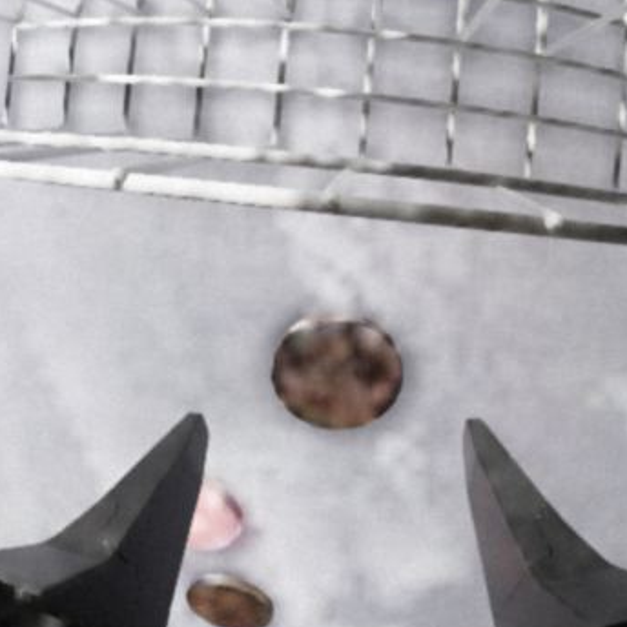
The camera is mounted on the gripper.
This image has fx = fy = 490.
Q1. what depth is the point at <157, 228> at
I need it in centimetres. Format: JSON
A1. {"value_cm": 16.8}

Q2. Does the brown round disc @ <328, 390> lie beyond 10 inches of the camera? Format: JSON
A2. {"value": false}

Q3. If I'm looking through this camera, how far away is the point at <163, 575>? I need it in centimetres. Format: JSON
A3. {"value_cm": 10.9}

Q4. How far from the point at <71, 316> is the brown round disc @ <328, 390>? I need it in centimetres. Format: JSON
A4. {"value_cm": 10.9}

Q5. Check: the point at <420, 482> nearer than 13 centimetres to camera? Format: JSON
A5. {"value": false}

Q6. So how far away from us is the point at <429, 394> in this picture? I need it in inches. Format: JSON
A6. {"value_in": 7.0}

